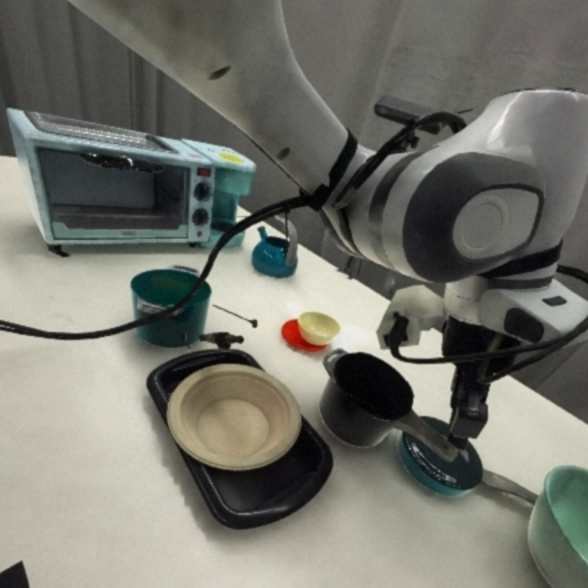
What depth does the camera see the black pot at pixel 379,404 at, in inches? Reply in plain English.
It's about 17.9 in away.
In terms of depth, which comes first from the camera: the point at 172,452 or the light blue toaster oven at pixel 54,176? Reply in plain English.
The point at 172,452, I think.
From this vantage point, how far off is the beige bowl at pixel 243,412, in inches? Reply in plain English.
It's 15.6 in away.
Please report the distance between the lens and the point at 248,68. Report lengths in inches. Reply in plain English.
The camera is 8.6 in from the point at 248,68.
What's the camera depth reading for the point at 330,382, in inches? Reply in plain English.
I'd estimate 15.8 in.
